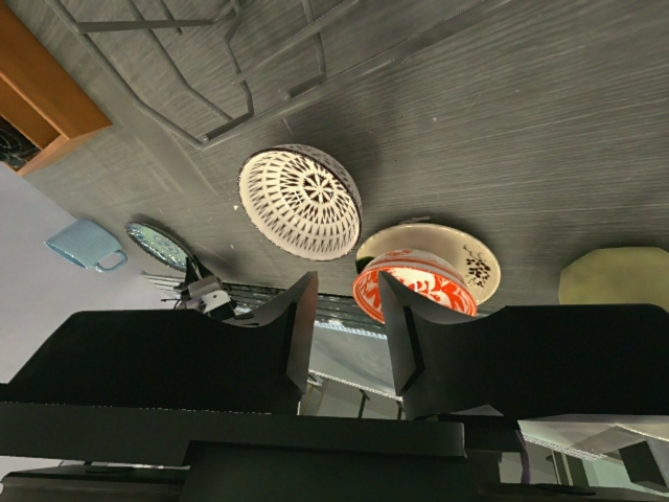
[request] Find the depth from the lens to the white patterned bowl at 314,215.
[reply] About 23.8 cm
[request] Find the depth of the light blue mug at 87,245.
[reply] About 50.6 cm
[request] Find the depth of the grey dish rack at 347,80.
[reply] About 7.7 cm
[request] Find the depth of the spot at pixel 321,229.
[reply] About 23.7 cm
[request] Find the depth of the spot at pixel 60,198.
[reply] About 50.1 cm
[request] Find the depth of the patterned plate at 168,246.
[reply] About 47.0 cm
